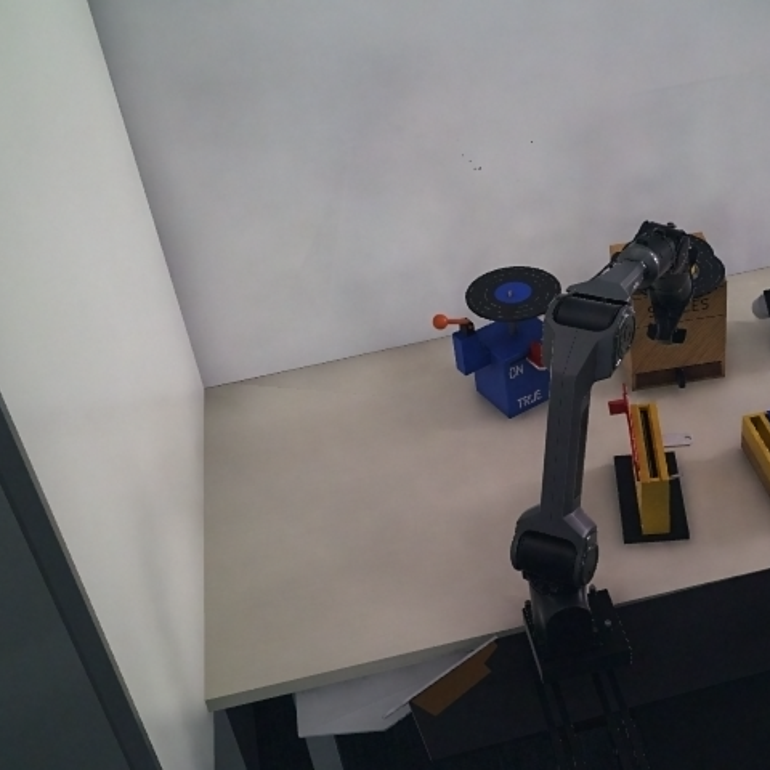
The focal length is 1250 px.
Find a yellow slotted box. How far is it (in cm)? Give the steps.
Location: (658, 509)
Edges: (648, 404), (662, 541)
Span in the image = √((662 - 648)² + (541 - 404)²) = 138 px
Actual span ≈ 20.3 cm
Depth = focal length · actual span / span in the image = 1250 · 20.3 / 138 = 183.9 cm
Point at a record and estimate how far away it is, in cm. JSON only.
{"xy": [490, 295], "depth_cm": 194.0}
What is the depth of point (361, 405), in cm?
206.3
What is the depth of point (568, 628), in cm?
153.5
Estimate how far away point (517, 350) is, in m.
1.943
